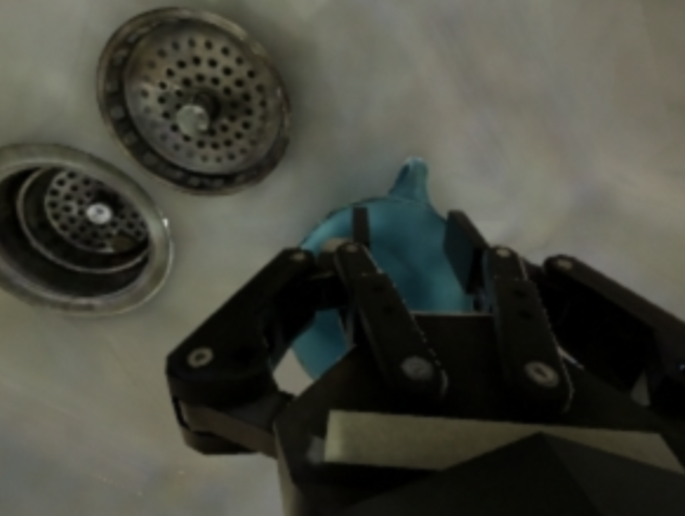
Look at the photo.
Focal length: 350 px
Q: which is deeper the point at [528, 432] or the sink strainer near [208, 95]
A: The sink strainer near [208, 95] lies farther out.
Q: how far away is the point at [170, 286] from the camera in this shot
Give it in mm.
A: It's about 236mm away.
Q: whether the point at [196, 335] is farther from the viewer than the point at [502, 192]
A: No.
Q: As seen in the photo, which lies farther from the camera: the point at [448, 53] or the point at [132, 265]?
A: It's the point at [132, 265].
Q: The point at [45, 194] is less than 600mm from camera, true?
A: Yes.
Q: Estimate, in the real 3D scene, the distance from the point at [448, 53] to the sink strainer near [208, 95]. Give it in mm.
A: Best guess: 124mm.
